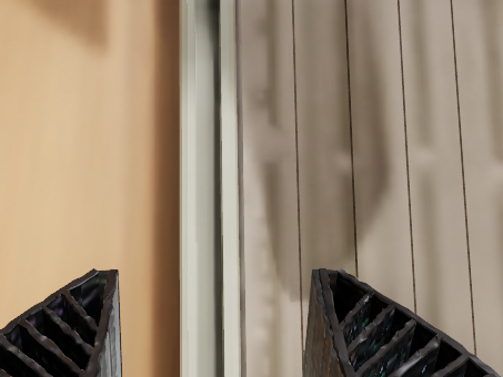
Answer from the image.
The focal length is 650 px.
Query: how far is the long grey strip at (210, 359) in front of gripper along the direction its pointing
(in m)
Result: Roughly 0.012 m.
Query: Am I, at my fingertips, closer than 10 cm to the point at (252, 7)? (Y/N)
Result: Y.
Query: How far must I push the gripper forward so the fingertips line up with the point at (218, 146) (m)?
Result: Something like 0.041 m.
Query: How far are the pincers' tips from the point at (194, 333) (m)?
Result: It measures 0.014 m.
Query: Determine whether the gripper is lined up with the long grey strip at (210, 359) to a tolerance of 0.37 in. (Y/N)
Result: N.
